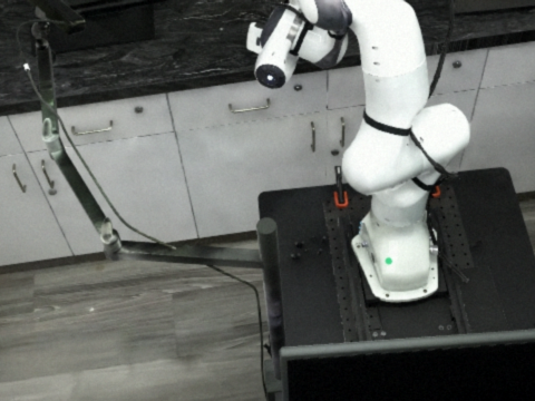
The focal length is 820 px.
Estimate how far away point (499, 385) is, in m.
1.314
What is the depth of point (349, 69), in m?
2.101
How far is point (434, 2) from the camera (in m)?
2.127
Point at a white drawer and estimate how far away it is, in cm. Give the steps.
Location: (225, 103)
Opposite edges: (171, 112), (326, 90)
Apparent size = √((326 − 171)² + (112 − 90)²) = 157 px
Real size ≈ 40.9 cm
Distance from the camera = focal length × real size ÷ apparent size = 820 × 40.9 ÷ 157 = 213.6 cm
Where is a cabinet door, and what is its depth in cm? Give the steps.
Location: (273, 150)
Opposite edges: (187, 185), (326, 164)
Apparent size = √((326 − 187)² + (185 − 164)²) = 141 px
Real size ≈ 41.5 cm
Distance from the camera = focal length × real size ÷ apparent size = 820 × 41.5 ÷ 141 = 241.3 cm
